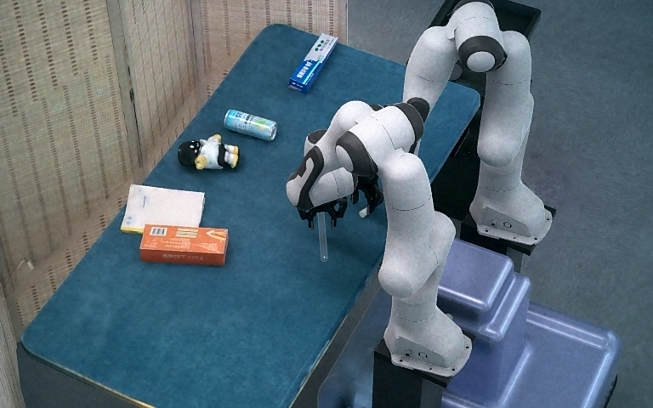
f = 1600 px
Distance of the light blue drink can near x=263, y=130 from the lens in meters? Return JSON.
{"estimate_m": 4.54}
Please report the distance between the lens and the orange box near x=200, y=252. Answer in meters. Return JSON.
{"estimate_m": 4.23}
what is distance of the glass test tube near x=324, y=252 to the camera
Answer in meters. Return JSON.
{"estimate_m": 4.27}
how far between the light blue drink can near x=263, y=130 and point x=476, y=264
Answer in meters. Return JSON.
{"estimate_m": 0.75}
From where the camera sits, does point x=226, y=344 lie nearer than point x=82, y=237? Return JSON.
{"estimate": true}
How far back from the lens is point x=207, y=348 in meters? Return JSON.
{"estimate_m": 4.08}
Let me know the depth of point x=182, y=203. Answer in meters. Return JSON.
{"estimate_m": 4.39}
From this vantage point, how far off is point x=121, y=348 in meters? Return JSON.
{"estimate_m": 4.08}
